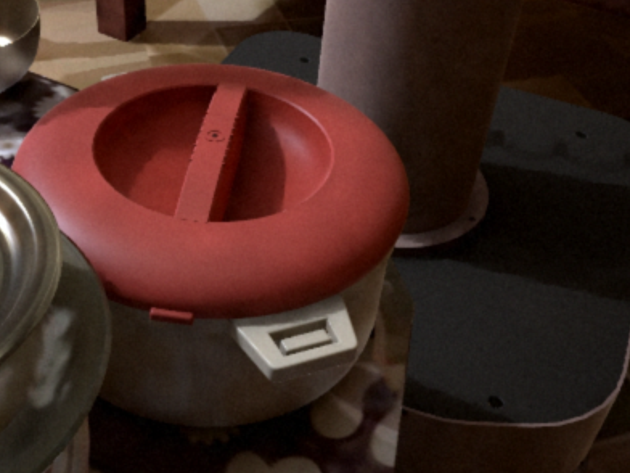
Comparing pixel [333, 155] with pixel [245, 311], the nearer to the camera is pixel [245, 311].
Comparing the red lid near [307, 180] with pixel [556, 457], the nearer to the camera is the red lid near [307, 180].
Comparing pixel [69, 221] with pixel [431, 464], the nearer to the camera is pixel [69, 221].
